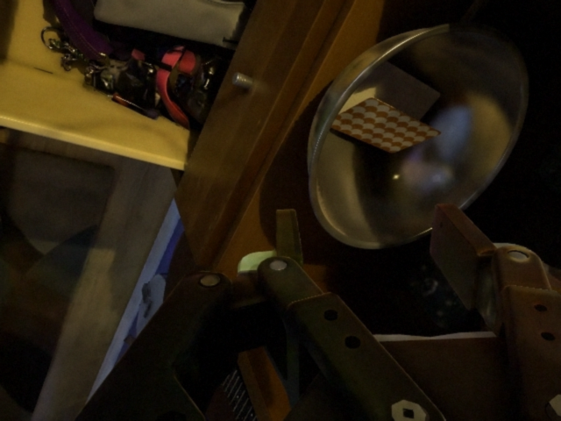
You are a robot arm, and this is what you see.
point (469, 319) along-axis offset from the fingertips: 9.5 in
forward distance from the gripper tips along the tool axis to point (424, 103): 9.7 in
sideways and up-down gripper shift to point (469, 319): 7.0 in right, then 9.0 in down
